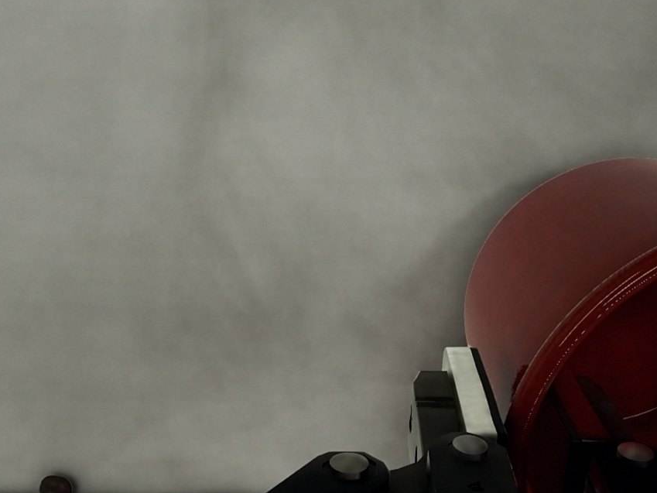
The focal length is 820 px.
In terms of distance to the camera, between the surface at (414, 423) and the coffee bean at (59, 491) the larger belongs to the coffee bean at (59, 491).
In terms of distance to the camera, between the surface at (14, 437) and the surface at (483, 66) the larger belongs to the surface at (14, 437).
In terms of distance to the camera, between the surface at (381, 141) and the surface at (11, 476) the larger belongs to the surface at (11, 476).
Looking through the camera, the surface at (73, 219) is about 232 mm away.
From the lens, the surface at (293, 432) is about 251 mm away.
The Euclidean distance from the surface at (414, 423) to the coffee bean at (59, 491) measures 151 mm.
